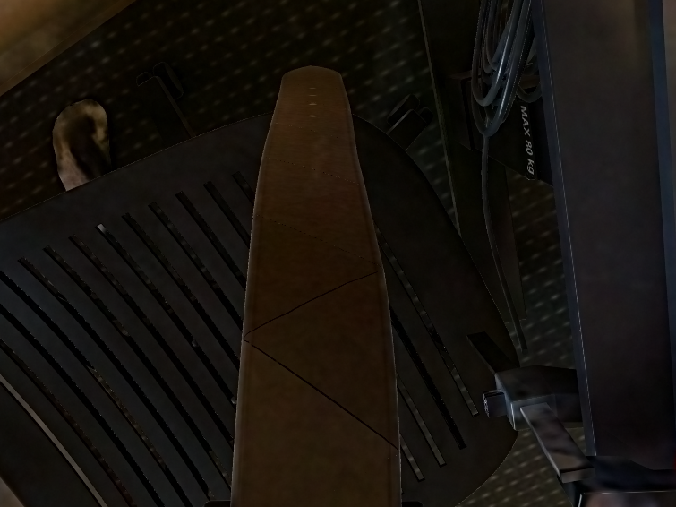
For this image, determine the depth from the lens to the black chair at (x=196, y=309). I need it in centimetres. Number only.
64.8
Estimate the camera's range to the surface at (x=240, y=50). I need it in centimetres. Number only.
95.9
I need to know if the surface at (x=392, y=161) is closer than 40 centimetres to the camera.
No
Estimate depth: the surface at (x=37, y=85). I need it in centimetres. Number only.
96.3
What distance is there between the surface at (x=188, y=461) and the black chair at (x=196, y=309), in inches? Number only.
7.2
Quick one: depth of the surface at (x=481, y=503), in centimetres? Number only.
115.7
